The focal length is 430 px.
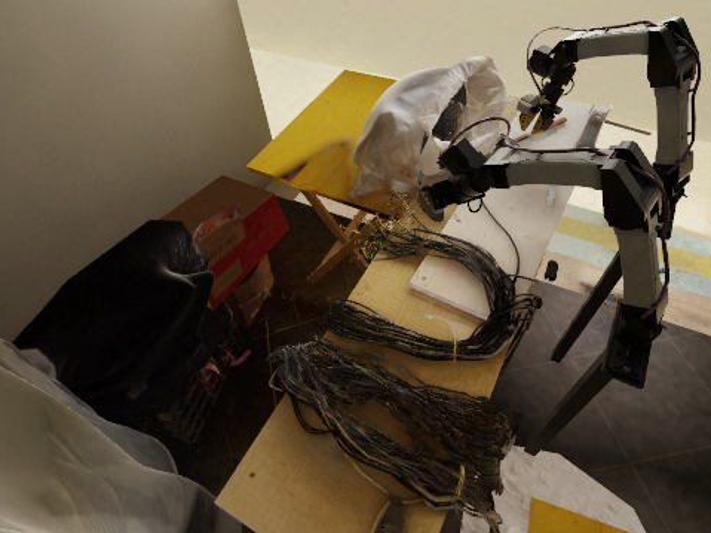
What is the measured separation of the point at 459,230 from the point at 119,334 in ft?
3.643

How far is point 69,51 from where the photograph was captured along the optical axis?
5.086 ft

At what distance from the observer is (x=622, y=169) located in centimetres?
72.2

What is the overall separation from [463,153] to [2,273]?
5.683ft

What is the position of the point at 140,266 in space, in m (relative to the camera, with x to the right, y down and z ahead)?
(-0.697, 0.001, 1.383)

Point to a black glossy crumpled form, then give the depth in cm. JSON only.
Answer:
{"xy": [158, 334], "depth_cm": 140.9}

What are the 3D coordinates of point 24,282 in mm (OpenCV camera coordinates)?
(-1324, 67, 1694)

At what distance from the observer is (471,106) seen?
1.460 m

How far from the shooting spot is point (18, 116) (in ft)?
4.847

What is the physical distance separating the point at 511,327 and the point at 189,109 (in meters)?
1.865

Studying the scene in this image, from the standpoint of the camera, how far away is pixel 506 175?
878 millimetres

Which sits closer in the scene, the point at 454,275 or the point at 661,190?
the point at 661,190

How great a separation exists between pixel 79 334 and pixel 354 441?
39.69 inches

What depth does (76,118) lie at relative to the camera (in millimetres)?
1655

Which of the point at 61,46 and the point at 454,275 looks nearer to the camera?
the point at 454,275

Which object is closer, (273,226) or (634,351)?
(634,351)

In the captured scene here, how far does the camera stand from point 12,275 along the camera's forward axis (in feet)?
5.390

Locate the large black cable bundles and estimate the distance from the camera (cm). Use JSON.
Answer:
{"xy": [422, 403], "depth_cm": 90.0}

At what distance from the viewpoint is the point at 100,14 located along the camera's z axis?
1602 mm
